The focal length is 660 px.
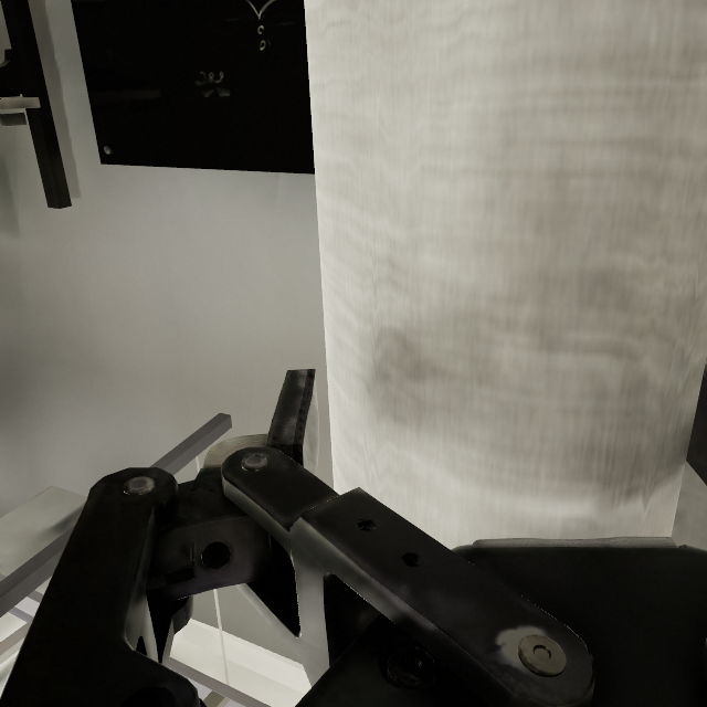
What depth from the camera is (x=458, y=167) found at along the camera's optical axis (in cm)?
11.6

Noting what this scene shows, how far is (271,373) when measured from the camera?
69.41 inches

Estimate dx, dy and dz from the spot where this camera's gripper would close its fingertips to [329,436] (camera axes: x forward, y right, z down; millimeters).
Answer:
(1580, -97, 215)

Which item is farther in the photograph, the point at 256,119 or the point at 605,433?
the point at 256,119

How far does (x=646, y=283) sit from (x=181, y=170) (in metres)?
1.678

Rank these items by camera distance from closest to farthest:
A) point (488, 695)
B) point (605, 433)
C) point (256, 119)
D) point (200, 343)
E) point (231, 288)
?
1. point (488, 695)
2. point (605, 433)
3. point (256, 119)
4. point (231, 288)
5. point (200, 343)

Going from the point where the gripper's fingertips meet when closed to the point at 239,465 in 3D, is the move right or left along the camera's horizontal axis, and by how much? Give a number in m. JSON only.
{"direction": "left", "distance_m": 0.054}

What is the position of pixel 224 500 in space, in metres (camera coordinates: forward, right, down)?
(0.112, -0.022, 0.025)

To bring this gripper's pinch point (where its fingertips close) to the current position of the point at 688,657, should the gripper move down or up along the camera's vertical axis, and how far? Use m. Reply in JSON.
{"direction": "down", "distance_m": 0.029}

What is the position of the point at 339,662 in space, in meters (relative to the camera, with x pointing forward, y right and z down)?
(0.079, -0.002, 0.037)

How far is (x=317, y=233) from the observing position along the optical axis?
1537 millimetres

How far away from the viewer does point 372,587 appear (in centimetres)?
8.2

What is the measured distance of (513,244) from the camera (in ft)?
0.375

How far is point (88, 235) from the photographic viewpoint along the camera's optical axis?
6.158 feet

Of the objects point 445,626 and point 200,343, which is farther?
point 200,343

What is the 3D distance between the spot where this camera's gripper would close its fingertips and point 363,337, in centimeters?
3.5

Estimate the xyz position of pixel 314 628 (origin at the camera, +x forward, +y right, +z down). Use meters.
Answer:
(0.098, -0.006, 0.041)

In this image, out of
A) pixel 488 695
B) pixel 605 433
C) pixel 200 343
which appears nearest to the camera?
pixel 488 695

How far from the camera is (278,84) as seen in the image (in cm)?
141.8

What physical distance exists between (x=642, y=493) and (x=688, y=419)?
0.057ft

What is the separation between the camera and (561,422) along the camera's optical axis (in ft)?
0.402

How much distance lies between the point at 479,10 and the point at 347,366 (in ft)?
0.299

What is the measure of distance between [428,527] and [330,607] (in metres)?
0.058

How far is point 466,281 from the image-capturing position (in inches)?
4.80

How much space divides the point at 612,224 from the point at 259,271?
158.4 cm

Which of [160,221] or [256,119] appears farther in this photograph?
[160,221]

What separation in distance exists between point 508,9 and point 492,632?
90 millimetres
